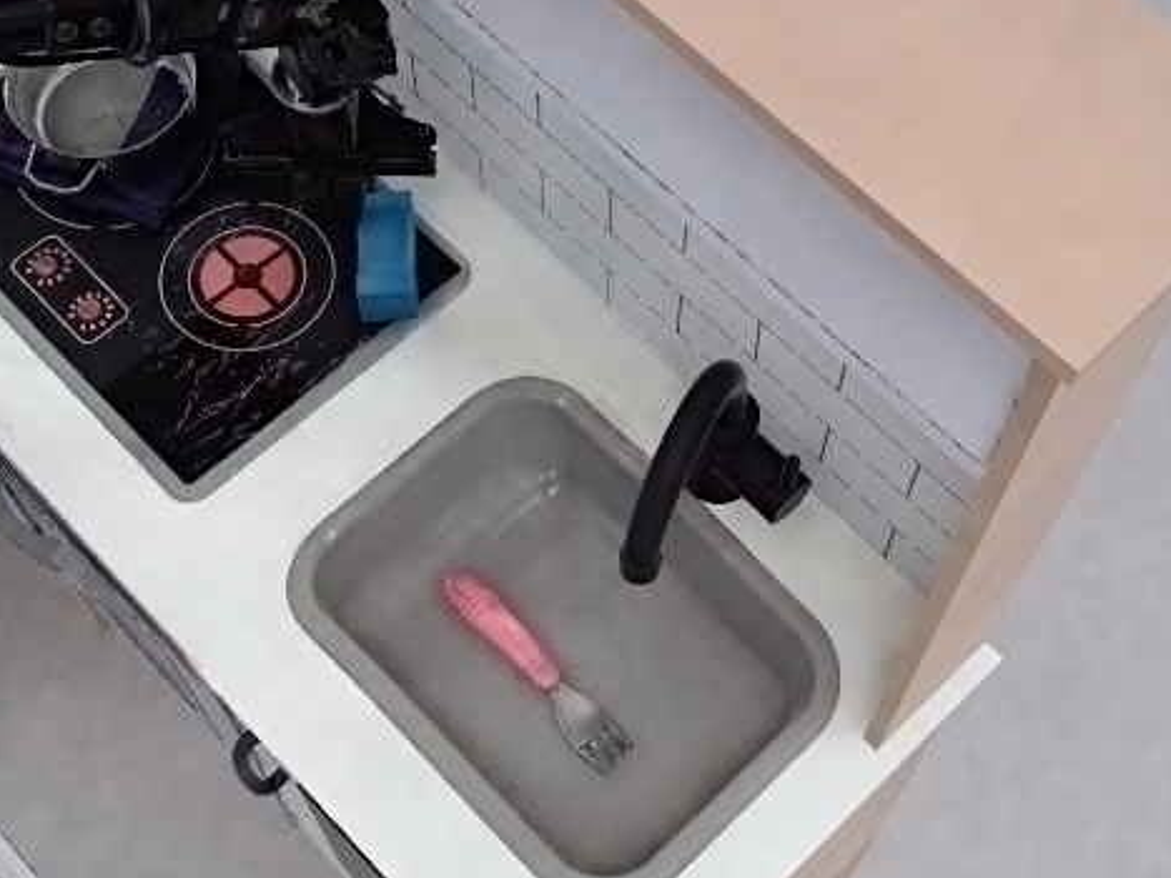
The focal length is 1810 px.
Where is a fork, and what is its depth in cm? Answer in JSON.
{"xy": [522, 648], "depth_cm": 92.2}
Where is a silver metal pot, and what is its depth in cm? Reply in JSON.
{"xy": [63, 104], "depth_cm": 97.5}
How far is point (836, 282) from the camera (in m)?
0.591
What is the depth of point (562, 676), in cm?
93.2
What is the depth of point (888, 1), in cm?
50.8
